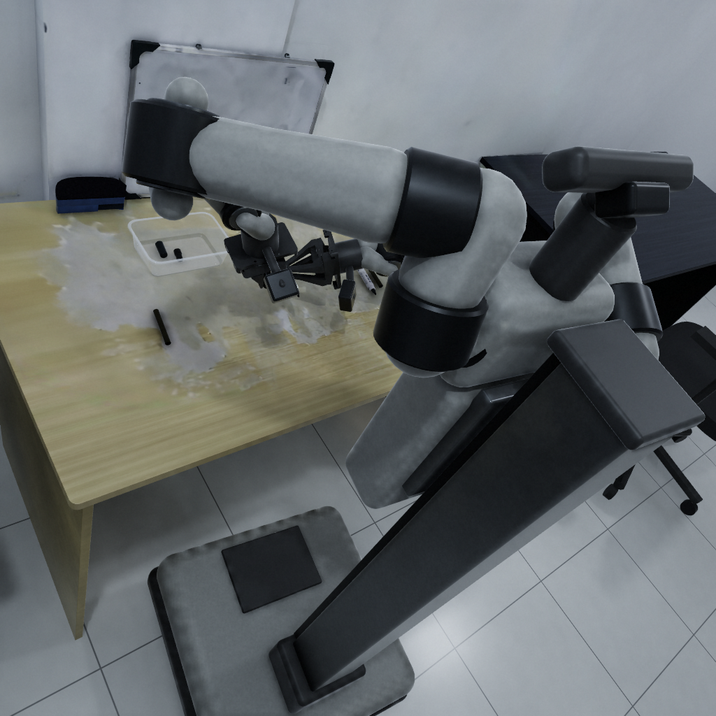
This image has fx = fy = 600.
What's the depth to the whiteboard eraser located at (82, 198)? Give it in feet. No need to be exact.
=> 4 feet
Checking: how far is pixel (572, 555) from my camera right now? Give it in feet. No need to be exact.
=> 6 feet
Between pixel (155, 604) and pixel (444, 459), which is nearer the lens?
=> Pixel (444, 459)
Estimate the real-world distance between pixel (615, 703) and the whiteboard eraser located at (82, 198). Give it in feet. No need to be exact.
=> 6 feet
